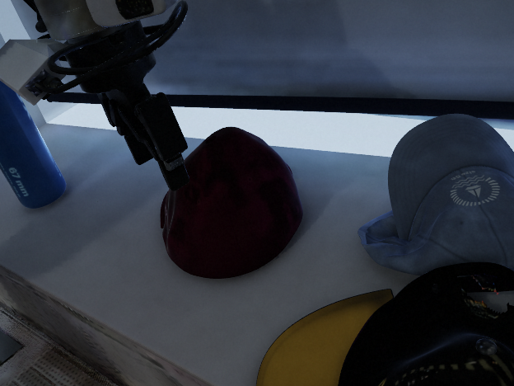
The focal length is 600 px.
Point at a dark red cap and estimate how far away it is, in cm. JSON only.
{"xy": [241, 200], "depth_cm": 64.1}
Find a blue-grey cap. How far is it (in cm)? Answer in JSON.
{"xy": [449, 197], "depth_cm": 58.4}
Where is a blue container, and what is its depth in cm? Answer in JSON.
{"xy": [17, 152], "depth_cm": 90.0}
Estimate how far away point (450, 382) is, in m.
0.42
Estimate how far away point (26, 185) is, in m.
0.93
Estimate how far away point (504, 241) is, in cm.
52.9
